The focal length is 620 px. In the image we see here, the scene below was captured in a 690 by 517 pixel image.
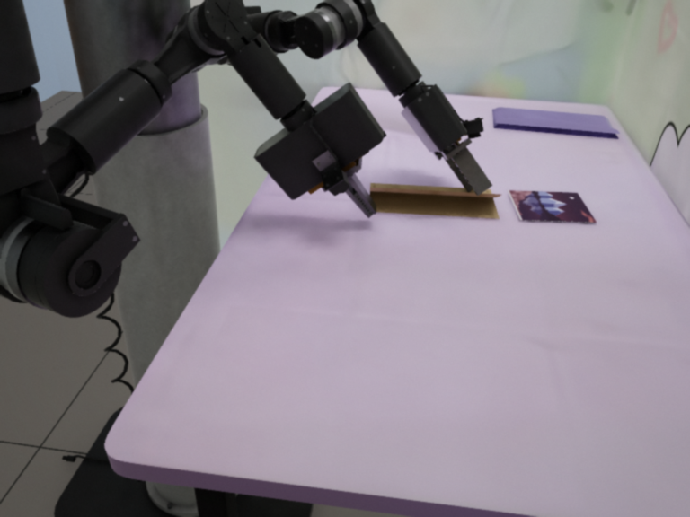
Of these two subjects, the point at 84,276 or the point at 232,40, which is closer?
the point at 84,276

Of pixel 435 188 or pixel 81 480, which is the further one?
pixel 81 480

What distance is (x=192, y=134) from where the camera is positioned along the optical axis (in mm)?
870

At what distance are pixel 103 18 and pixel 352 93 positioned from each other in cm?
32.0

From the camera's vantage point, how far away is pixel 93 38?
0.771m

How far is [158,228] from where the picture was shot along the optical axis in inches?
35.61

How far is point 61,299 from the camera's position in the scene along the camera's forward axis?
0.482 m

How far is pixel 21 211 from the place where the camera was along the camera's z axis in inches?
19.43

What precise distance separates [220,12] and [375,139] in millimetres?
224

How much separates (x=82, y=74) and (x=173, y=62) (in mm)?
201

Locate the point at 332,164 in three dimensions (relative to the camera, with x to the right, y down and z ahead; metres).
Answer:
(-0.015, -0.114, 0.756)

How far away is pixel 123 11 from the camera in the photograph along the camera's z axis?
75.2 cm

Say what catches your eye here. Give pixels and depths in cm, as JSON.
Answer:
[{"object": "flat purple rectangle", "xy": [506, 120], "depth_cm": 114.7}, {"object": "tan rectangular paper", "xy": [394, 201], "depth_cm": 87.9}]

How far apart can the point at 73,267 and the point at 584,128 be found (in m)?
0.941

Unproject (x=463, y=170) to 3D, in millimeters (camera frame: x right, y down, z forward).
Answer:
(157, -118, 824)

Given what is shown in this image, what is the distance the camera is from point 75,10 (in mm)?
764

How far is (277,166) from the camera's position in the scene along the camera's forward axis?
766 mm

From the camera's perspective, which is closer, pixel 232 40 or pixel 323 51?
pixel 232 40
